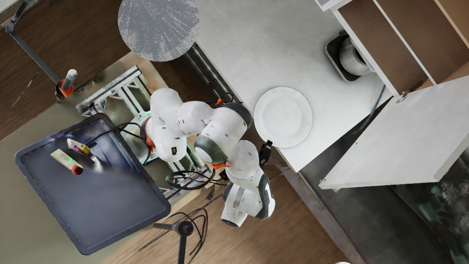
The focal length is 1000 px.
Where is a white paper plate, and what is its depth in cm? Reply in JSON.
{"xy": [291, 119], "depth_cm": 374.7}
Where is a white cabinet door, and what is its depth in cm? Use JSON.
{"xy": [381, 158], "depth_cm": 284.7}
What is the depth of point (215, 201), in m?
4.594
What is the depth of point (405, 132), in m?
2.845
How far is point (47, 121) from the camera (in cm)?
370.8
